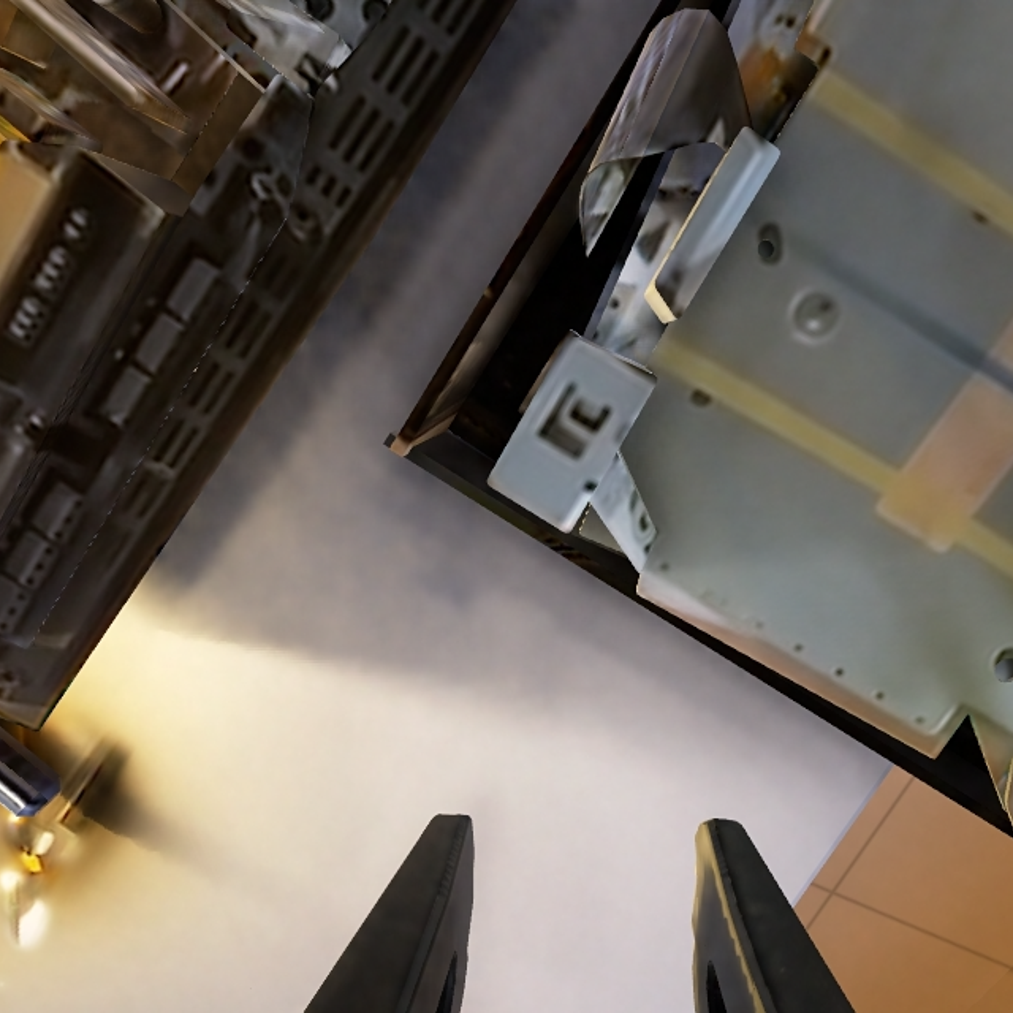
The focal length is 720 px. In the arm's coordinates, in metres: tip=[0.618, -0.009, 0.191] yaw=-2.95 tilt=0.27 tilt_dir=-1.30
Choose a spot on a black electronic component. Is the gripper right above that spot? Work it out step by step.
Black electronic component: at (62, 371)
Going straight down, the gripper lands at: (592, 588)
Offset right in the picture ~ -0.100 m
Offset up in the picture ~ 0.055 m
Picture right, in the arm's axes = (cos(yaw), sin(yaw)) = (cos(-2.95), sin(-2.95)) = (-0.982, -0.190)
Picture up, in the arm's axes = (-sin(yaw), cos(yaw)) = (0.190, -0.982)
Move = offset right * picture right + offset up * picture up = -0.100 * (-0.982, -0.190) + 0.055 * (0.190, -0.982) = (0.109, -0.035) m
Goal = tip + move = (0.618, -0.009) + (0.109, -0.035) = (0.727, -0.044) m
Distance to move = sqrt(0.109**2 + (-0.035)**2) = 0.114 m
Lined up (within 0.02 m)? 0.114 >= 0.02, so no
